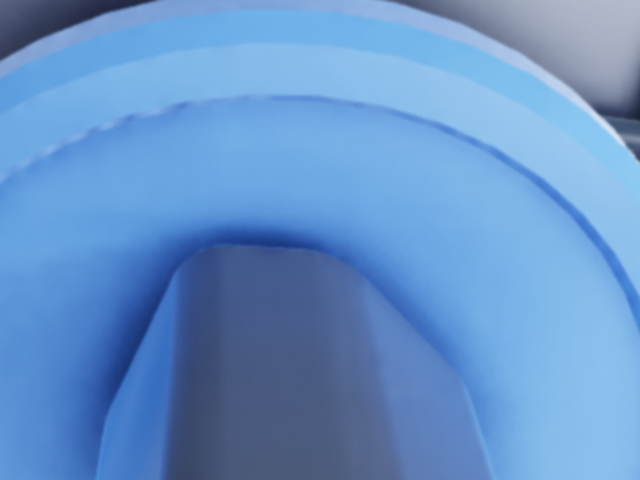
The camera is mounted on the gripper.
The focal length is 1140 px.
Q1. What's the depth to the surface at (52, 220) (cm)? Number only.
A1. 9.9

Q2. Range to the surface at (312, 181) (cm)? Number only.
A2. 9.9

Q3. From the camera, how far is the surface at (474, 44) (cm)? Number only.
A3. 9.5

Q4. Find the depth of the surface at (54, 419). Use cm. Number only.
A4. 10.9

